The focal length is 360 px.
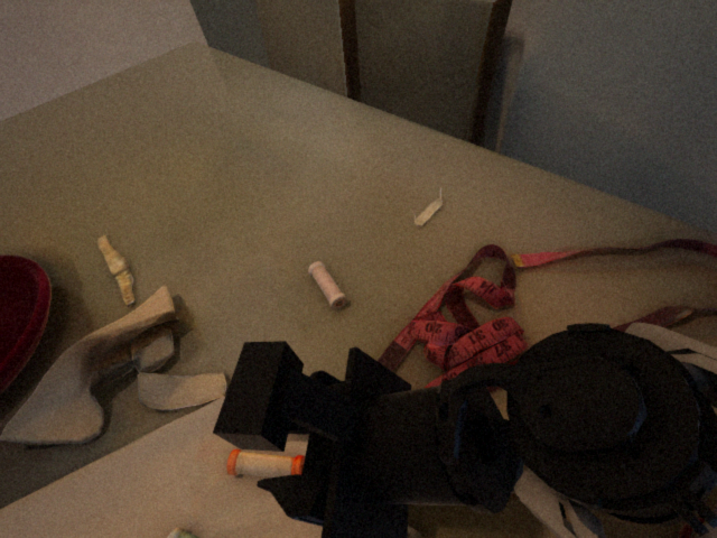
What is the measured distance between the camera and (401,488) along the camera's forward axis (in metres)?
0.180

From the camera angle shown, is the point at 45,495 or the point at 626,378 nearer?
the point at 626,378

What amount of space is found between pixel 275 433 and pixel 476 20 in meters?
0.707

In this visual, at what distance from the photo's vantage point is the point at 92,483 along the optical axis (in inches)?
11.64

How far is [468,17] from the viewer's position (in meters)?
0.618

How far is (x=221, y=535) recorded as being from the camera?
0.262m

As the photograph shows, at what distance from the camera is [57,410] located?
12.82 inches

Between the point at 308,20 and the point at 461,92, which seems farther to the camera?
the point at 308,20

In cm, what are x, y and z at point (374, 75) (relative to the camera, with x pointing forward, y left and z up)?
(84.7, -3.8, 44.9)

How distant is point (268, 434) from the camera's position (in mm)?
151

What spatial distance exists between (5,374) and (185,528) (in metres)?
0.239

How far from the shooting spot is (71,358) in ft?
1.092

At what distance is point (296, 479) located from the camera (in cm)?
20.2

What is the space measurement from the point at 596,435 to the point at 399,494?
4.01 inches

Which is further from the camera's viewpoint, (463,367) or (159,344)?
(159,344)

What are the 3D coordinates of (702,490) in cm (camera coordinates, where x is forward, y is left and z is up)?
(13.8, -13.1, -8.4)

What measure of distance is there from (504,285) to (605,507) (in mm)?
256
